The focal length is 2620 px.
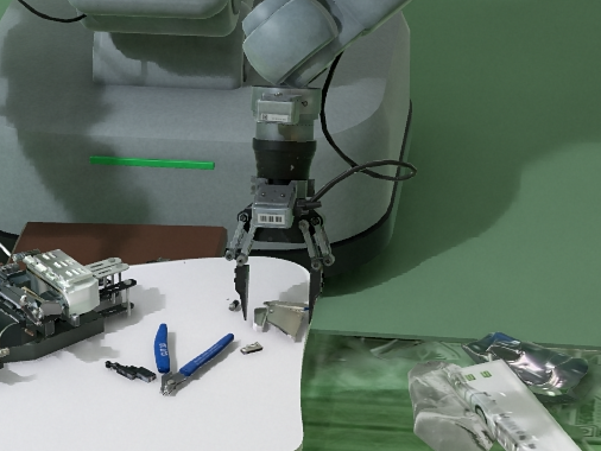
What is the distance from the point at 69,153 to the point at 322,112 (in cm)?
59.2

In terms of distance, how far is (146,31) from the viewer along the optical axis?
329.2 cm

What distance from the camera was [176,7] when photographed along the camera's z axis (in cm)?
318.5

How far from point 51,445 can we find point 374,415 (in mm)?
651

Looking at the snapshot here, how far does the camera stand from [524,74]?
4.050 meters

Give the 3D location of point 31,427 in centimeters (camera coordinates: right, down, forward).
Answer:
(-27.1, 20.4, 263.7)

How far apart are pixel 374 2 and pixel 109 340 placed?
456 millimetres

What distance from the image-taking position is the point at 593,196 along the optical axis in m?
3.673

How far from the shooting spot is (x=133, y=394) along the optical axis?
269.4cm

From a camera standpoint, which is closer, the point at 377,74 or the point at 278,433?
the point at 278,433

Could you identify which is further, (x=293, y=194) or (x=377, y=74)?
(x=377, y=74)

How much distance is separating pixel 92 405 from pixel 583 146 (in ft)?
4.383

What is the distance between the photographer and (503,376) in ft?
10.471

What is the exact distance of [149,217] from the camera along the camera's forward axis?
3.353 meters

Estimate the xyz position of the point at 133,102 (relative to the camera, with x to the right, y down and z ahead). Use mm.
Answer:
(-214, -158, 3359)

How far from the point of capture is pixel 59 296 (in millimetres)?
2760

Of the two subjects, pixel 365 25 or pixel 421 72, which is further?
pixel 421 72
